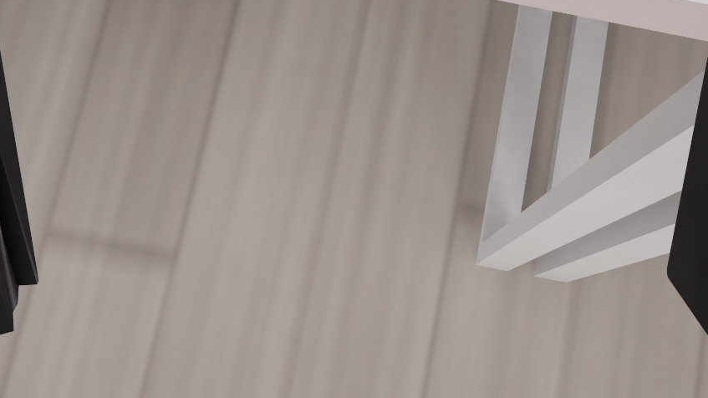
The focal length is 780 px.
**Find the distance between point x=662, y=106 and the camera.**
378 millimetres

**Can you measure point x=662, y=106 to point x=1, y=331?**
357 millimetres

**What's the camera depth reading for point x=552, y=263?**
852 millimetres

**Please verify whether the lens is less than 200 millimetres from point x=1, y=331. Yes or no?**
yes

**Order point x=666, y=250 and point x=536, y=98 by distance to the camera: which is closest?**
point x=666, y=250

